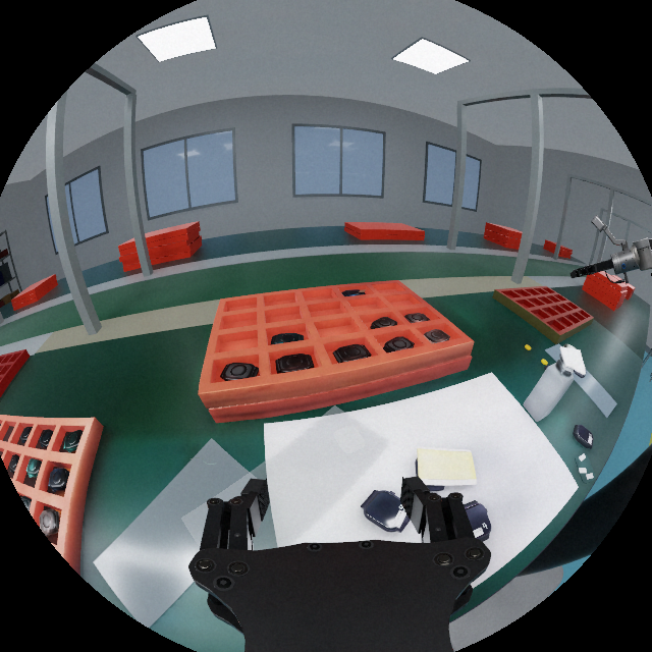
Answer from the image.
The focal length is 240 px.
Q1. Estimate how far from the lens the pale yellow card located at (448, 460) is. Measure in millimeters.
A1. 241 mm.

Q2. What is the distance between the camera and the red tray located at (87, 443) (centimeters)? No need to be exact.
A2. 21 cm.

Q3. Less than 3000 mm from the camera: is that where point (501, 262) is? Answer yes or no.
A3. Yes.

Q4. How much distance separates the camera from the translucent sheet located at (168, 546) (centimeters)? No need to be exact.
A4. 15 cm.

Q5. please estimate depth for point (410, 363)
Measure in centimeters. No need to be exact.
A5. 36 cm.

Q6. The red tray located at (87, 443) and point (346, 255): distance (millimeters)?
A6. 1071 mm.

